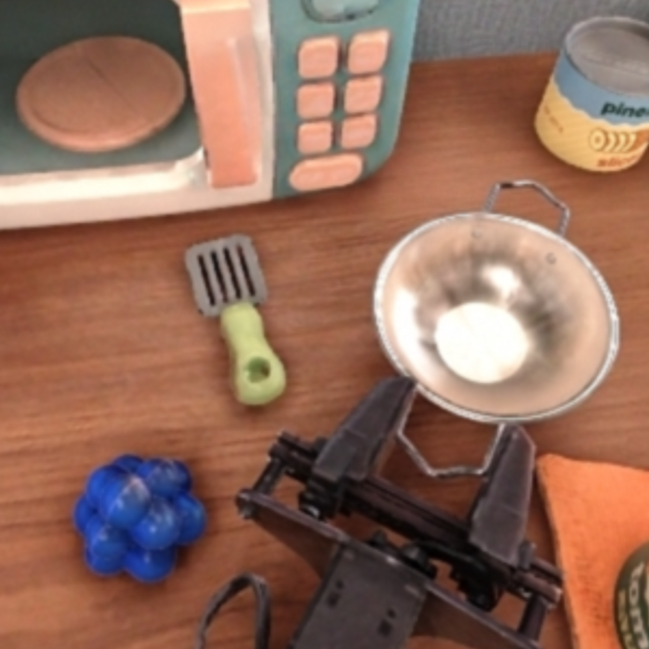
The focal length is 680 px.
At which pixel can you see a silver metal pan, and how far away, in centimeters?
(485, 282), 30.6 centimeters

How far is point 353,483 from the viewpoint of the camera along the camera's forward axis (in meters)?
0.222

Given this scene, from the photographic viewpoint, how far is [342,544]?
205 millimetres

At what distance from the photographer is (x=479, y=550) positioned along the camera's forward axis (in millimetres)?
202

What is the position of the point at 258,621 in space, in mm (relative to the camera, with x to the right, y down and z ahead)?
(-18, 83, 201)

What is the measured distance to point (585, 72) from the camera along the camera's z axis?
34.1cm

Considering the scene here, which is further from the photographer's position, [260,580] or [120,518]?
[120,518]

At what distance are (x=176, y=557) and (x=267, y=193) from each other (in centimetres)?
17.4

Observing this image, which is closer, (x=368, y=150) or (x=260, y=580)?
(x=260, y=580)

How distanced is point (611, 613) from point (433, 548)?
9.6cm

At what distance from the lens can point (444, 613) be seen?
20.4 cm

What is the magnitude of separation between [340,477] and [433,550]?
0.114ft

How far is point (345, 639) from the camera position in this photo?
189mm

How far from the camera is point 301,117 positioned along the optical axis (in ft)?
0.983

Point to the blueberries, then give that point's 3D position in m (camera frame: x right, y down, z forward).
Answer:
[117,518], at (-0.069, 0.065, 0.239)

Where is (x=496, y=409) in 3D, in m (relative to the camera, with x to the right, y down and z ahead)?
(0.068, 0.033, 0.271)

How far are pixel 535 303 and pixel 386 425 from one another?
108 millimetres

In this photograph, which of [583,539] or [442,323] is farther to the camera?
[442,323]

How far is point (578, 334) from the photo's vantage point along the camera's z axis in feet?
0.926
